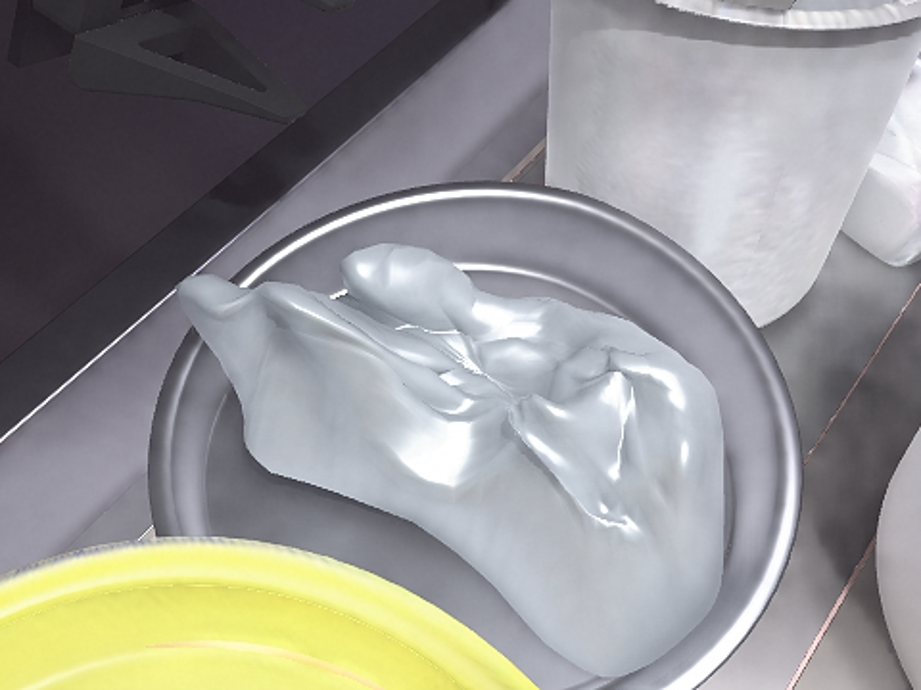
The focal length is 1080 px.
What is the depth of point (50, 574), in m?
0.301
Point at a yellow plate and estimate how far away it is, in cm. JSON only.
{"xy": [261, 650], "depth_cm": 30.9}
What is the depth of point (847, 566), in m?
0.451
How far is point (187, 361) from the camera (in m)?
0.401
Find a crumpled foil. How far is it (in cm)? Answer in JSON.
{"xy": [547, 437], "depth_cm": 32.1}
